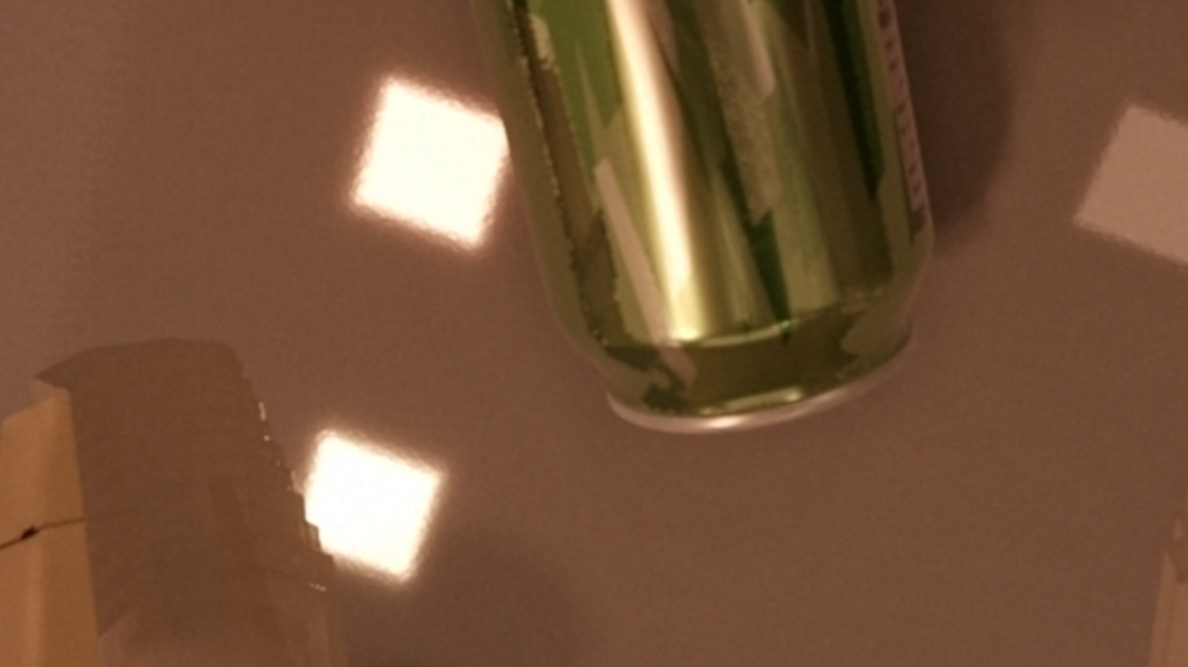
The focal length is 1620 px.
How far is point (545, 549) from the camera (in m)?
0.336
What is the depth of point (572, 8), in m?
0.231
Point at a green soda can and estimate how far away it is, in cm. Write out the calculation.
Pixel: (779, 83)
Edges: (509, 151), (906, 81)
Apparent span = √((906 − 509)² + (151 − 81)²) = 403 px
Real span ≈ 6.3 cm
Depth = focal length × real span / apparent span = 1620 × 6.3 / 403 = 25.3 cm
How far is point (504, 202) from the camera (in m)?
0.310
